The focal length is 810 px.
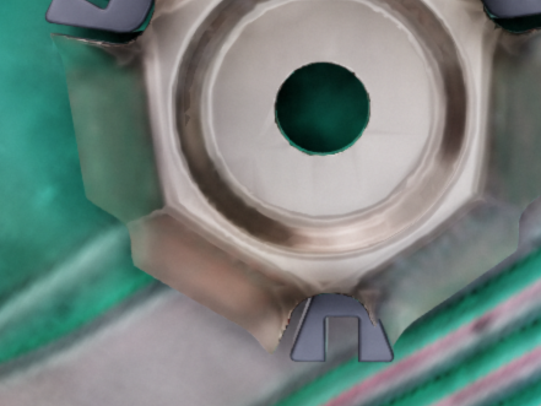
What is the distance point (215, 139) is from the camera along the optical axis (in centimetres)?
13.4

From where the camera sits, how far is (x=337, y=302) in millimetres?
140

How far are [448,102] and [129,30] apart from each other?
53 millimetres

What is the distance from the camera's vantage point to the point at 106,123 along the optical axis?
137 mm

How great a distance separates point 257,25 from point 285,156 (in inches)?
0.86

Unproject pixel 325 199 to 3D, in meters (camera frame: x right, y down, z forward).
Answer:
(0.009, -0.001, 0.135)

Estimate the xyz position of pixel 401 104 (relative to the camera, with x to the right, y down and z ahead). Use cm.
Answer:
(2.1, -1.6, 13.1)

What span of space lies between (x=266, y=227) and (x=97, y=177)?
0.102 feet

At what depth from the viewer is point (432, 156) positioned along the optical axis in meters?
0.13

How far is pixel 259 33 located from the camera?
12.9 centimetres

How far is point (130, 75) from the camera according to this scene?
13.0cm

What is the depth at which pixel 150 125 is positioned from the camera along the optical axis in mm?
130

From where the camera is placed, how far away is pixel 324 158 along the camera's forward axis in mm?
134
